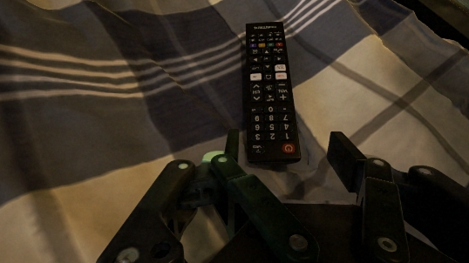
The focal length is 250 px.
> Find: distance between gripper tips and the black remote control near (270,50). Answer in centimetres.
11.3
> Tell me which is closer to the gripper: point (455,170) or point (187,2).
point (455,170)
> If I'm looking through this camera, how far away is point (412,67) in centimetres?
29.0
> In gripper terms, how much left/right and up/down until the tool tip points at point (412,67) in centimetres? Positive means right and down.
[17.2, -2.6]
